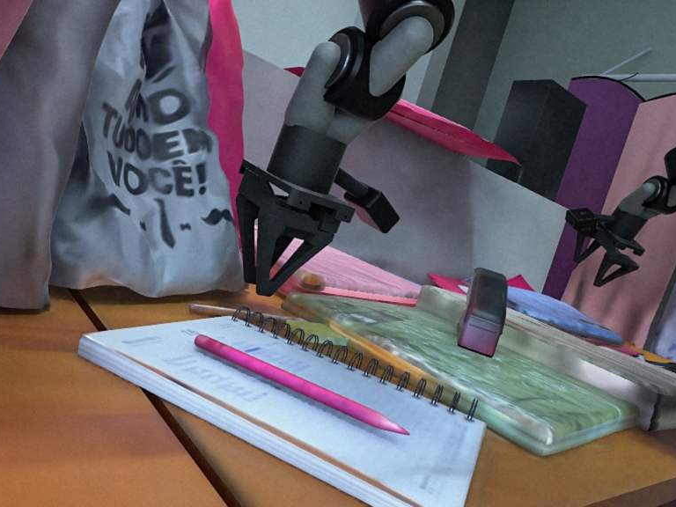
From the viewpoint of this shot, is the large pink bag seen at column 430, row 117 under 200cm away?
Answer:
yes
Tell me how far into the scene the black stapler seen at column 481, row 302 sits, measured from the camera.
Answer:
52.8cm
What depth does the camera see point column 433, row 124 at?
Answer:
95.7cm
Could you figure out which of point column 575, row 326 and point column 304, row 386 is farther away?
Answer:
point column 575, row 326
